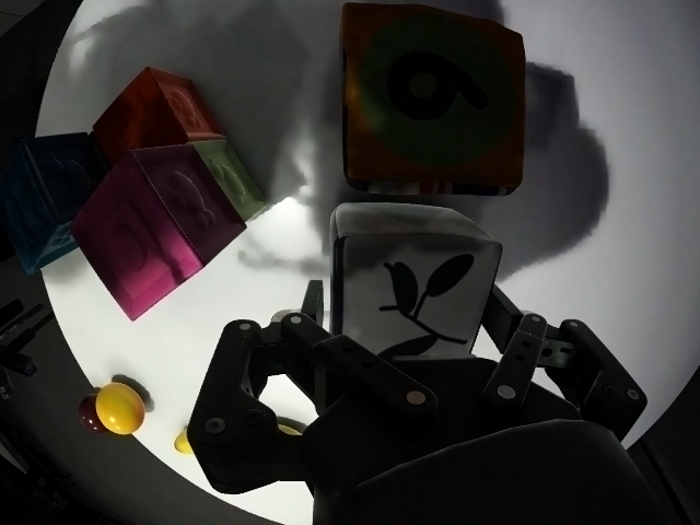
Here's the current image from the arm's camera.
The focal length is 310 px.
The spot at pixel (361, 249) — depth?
134 millimeters
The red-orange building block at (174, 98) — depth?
143 millimeters
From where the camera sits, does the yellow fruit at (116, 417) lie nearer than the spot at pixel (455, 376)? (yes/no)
No
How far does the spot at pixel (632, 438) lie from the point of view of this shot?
344 millimeters
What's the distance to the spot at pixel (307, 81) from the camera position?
174 millimeters
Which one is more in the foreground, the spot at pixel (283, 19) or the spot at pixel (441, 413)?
The spot at pixel (441, 413)
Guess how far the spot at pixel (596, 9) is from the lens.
136 millimeters
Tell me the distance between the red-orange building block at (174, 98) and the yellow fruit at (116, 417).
306 millimeters
